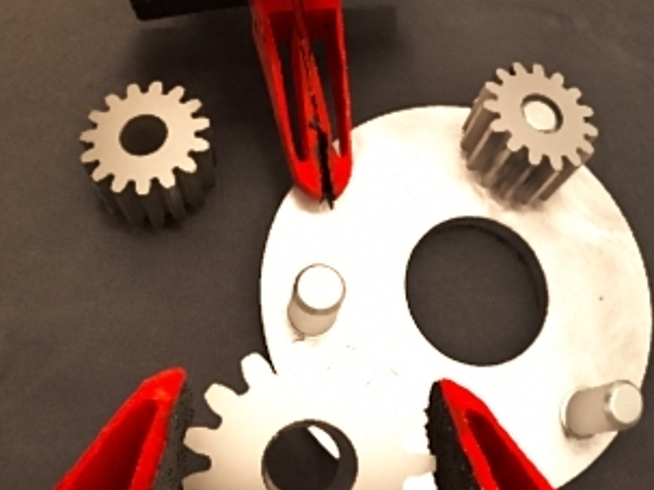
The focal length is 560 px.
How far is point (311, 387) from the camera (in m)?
0.089
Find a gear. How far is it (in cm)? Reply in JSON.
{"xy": [152, 171], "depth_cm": 16.4}
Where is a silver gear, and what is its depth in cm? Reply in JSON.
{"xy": [247, 486], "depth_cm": 8.3}
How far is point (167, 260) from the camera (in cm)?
18.1
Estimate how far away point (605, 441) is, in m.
0.148
